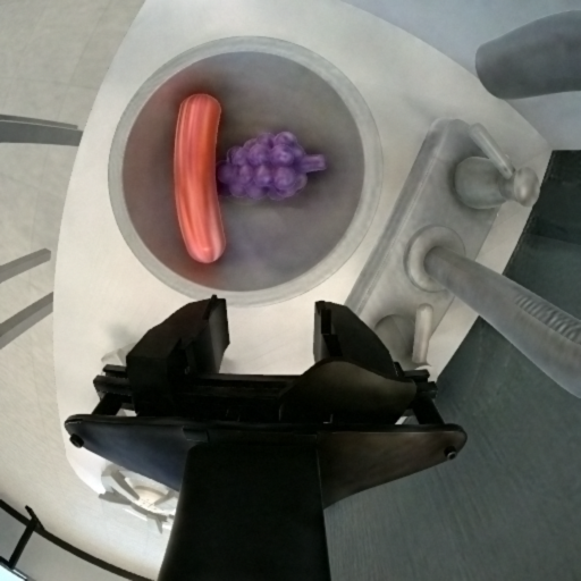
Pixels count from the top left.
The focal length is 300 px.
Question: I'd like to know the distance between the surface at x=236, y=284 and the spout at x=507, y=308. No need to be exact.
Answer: The actual distance between the surface at x=236, y=284 and the spout at x=507, y=308 is close to 15 cm.

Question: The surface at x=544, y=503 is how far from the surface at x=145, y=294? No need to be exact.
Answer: Taking depth into account, the surface at x=145, y=294 and the surface at x=544, y=503 are 29 cm apart.

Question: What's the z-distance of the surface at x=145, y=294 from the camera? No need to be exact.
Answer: The surface at x=145, y=294 has a depth from the camera of 18 cm.

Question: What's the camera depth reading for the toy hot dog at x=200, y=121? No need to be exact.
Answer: The image puts the toy hot dog at x=200, y=121 at a depth of 15 cm.

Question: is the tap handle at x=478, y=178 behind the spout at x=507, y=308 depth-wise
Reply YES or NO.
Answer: YES

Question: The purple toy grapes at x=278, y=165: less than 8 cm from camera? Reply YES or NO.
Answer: NO

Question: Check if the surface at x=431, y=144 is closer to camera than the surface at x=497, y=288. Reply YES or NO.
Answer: NO

